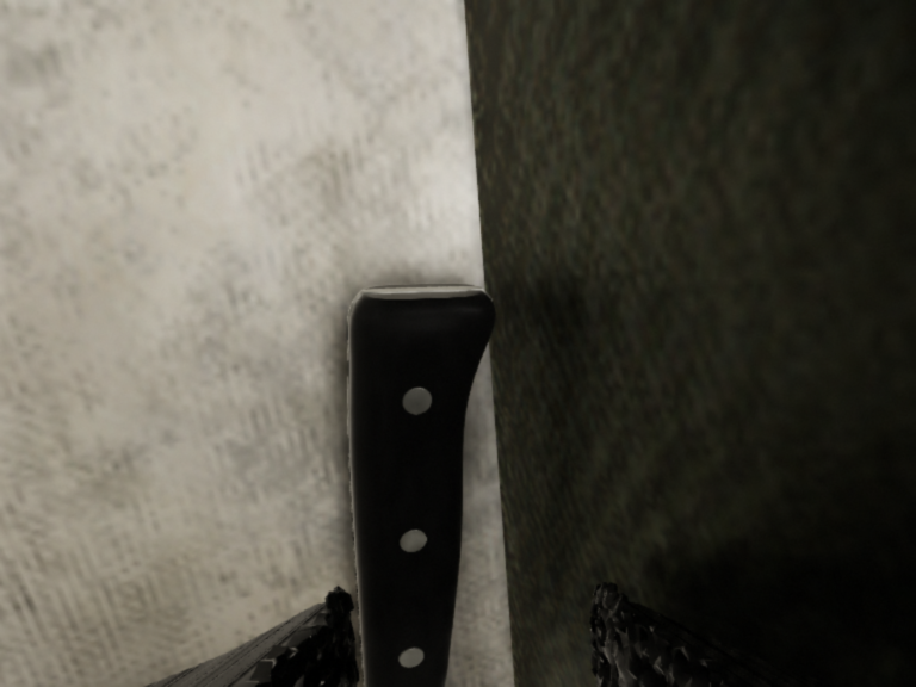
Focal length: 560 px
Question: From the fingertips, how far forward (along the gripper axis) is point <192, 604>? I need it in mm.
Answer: 32 mm.

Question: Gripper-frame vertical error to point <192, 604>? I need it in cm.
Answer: Shift 1.6 cm down.

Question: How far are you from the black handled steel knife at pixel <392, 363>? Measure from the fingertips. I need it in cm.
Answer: The gap is 4.8 cm.

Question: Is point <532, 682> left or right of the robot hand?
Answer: I'd say right.

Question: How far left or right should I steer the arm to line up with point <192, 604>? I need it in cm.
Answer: Roughly 6.4 cm to the left.

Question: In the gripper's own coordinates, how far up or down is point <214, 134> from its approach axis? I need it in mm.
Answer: You'd move 85 mm up.

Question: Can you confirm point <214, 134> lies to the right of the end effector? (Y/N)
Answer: N

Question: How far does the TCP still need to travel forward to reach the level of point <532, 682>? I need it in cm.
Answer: 4.7 cm more.

